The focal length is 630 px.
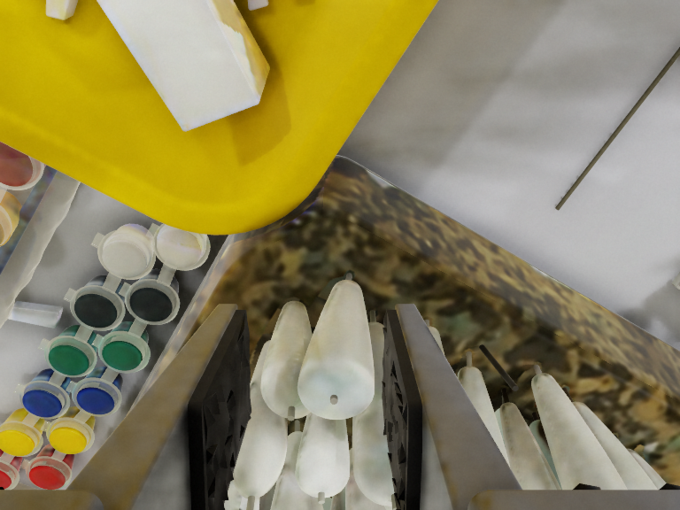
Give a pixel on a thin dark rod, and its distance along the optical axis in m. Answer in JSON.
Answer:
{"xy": [505, 374], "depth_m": 0.178}

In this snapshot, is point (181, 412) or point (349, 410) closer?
point (181, 412)

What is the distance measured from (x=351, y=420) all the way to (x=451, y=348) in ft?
0.148

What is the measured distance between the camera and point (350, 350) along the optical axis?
147 mm

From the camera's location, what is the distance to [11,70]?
0.180 meters

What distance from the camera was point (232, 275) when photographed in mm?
189

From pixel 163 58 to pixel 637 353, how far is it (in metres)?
0.187

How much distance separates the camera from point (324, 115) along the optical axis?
0.566 ft

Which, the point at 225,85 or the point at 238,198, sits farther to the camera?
the point at 238,198

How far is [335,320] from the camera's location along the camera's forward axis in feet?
0.516

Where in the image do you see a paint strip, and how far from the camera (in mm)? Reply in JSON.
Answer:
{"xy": [23, 440], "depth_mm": 275}

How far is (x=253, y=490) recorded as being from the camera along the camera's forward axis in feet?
0.510

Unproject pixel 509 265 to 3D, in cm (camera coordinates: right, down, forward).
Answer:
(6.0, 0.4, 22.4)

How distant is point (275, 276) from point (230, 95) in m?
0.053

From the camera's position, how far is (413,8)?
157 millimetres

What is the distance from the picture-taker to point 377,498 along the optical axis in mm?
138

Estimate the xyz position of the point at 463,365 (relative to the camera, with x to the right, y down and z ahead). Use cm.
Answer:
(4.0, 3.6, 20.5)

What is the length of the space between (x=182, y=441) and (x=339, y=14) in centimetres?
13.2

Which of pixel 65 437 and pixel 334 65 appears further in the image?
pixel 65 437
